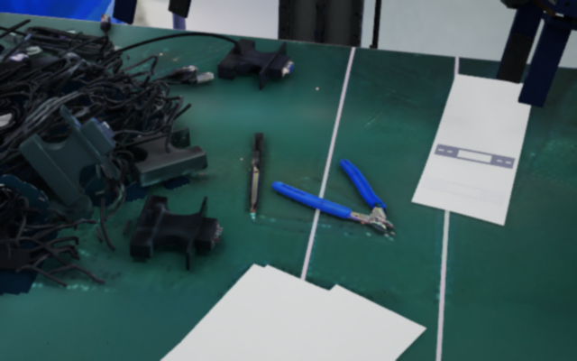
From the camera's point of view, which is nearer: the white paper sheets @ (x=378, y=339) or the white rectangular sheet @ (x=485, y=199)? white paper sheets
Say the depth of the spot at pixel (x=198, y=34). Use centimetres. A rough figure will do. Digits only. 138
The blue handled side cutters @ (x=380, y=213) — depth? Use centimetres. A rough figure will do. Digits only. 115
